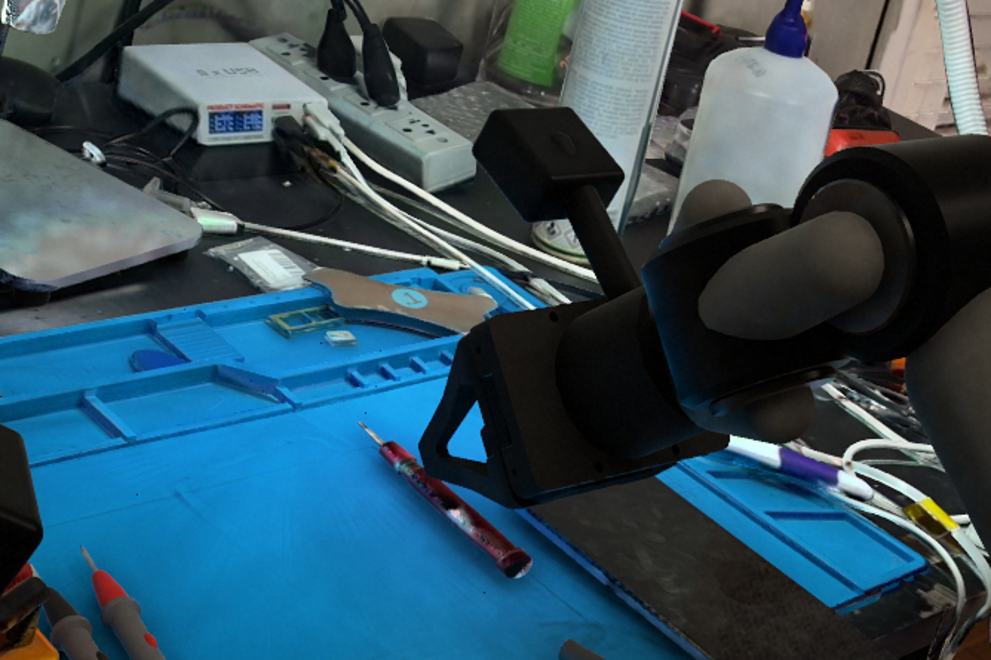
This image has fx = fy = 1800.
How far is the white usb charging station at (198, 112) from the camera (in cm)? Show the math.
True span ~ 11.6 cm
Edge pixels: (123, 115), (327, 108)
Span in the image = sqrt((327 - 123)**2 + (115 - 108)**2) = 204 px
Depth = focal length * true span / span in the image = 1800 * 11.6 / 204 = 102.4 cm
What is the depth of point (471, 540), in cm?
71.2
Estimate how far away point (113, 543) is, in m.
0.659
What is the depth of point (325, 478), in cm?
73.4
